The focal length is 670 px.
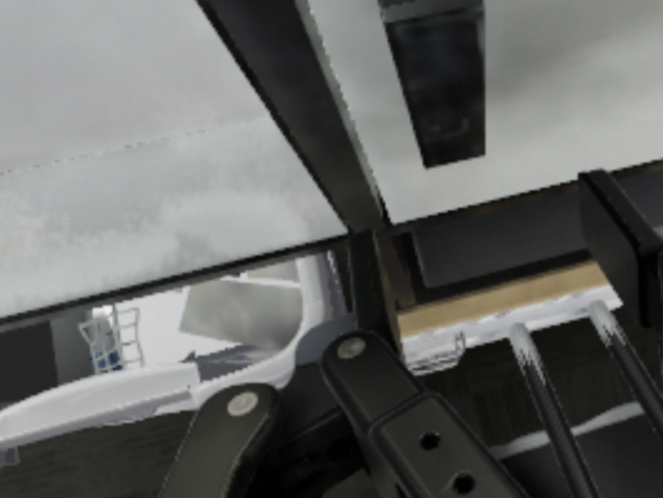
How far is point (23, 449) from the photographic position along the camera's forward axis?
172.6cm

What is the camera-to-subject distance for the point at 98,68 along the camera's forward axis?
0.17 m

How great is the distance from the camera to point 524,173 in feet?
1.06

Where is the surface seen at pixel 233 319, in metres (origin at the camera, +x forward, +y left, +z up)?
(0.735, 0.081, -0.067)

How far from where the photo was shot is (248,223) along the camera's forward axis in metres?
0.32

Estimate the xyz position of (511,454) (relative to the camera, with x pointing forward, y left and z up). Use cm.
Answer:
(9.7, -2.8, -3.0)

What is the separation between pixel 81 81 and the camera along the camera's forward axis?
0.584ft

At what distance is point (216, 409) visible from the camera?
120mm

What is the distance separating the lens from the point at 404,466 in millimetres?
93

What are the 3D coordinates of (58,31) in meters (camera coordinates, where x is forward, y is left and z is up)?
(0.157, 0.051, 0.046)

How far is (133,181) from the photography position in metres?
0.25

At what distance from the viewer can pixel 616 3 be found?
17.1 cm
